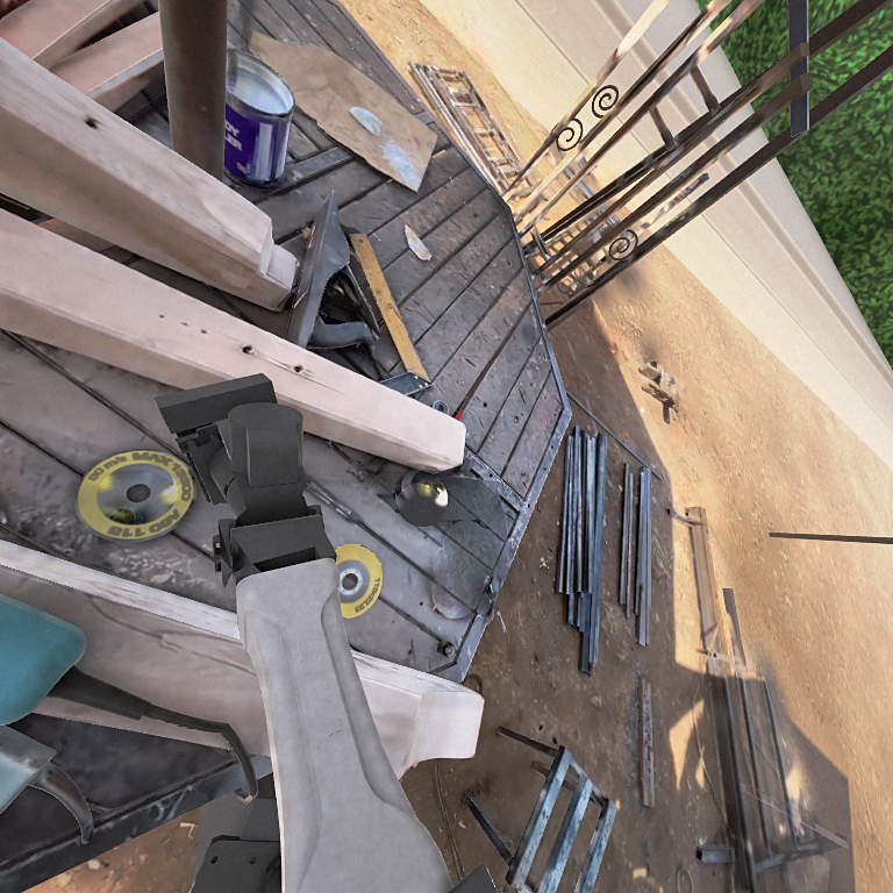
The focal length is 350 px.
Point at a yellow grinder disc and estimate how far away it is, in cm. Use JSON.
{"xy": [155, 519], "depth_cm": 41.4}
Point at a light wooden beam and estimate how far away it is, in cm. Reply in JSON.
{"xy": [178, 338], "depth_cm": 37.3}
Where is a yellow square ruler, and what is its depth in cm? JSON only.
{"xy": [385, 301], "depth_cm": 66.0}
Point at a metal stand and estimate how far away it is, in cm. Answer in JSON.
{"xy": [548, 795], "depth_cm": 100.1}
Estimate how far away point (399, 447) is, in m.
0.528
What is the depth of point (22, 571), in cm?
26.0
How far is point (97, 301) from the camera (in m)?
0.338
